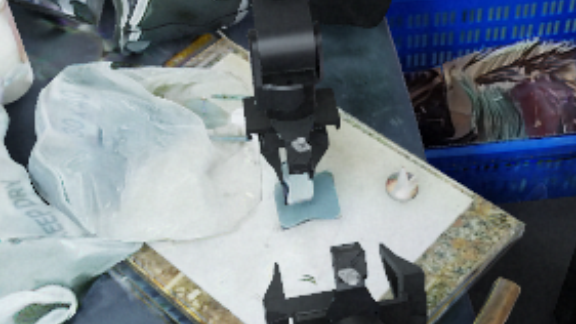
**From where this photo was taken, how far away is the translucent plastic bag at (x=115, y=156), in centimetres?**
Approximately 108 cm.

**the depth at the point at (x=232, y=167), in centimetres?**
Approximately 112 cm.

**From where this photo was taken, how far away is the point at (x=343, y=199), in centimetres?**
Approximately 108 cm.

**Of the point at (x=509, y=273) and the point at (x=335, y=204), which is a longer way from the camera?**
The point at (x=509, y=273).

